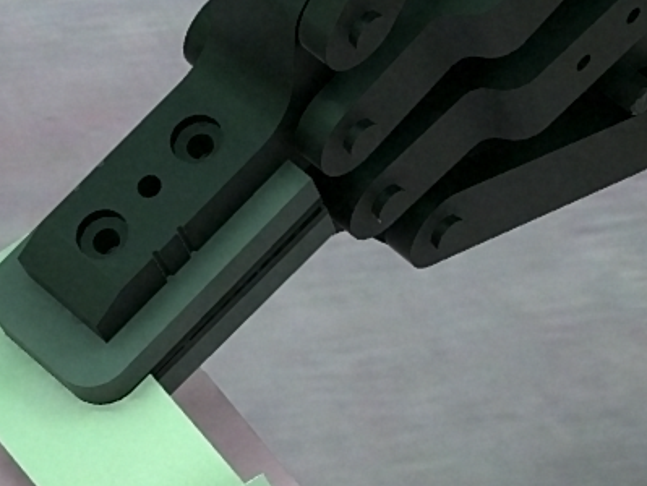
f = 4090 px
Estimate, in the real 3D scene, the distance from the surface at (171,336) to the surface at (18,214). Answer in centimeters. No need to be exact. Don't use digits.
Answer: twenty-four centimetres
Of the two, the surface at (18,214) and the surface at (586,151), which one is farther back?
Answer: the surface at (18,214)
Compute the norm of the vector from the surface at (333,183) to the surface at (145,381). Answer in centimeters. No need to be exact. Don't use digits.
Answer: three centimetres
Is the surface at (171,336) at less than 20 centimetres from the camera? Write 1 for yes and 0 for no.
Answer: 0
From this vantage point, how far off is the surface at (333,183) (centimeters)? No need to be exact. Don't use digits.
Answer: fifty centimetres
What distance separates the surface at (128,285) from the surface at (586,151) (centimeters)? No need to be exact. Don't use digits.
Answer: eight centimetres
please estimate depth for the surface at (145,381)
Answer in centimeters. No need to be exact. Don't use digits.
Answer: forty-nine centimetres
